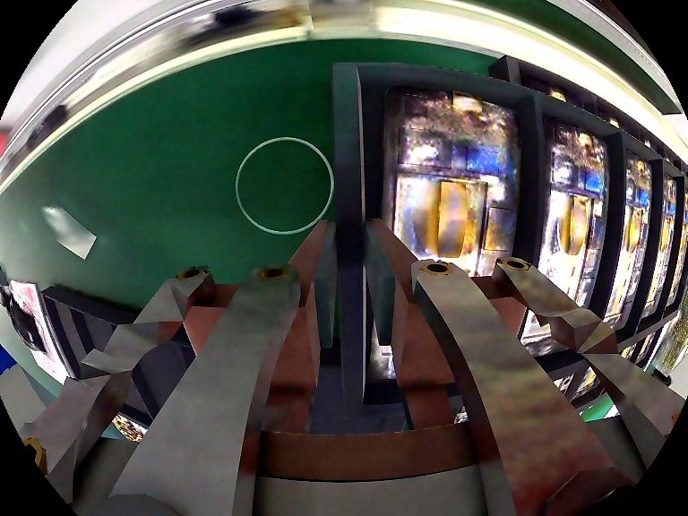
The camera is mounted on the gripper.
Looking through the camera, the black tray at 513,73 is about 113 mm away.
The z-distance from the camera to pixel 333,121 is 93 mm.
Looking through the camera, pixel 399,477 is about 16 mm away.
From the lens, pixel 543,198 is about 99 mm away.
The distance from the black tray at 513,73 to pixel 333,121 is 139 mm.
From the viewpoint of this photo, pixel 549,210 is 111 mm away.
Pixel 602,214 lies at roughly 109 mm from the camera.
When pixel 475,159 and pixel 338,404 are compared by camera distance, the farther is pixel 338,404.
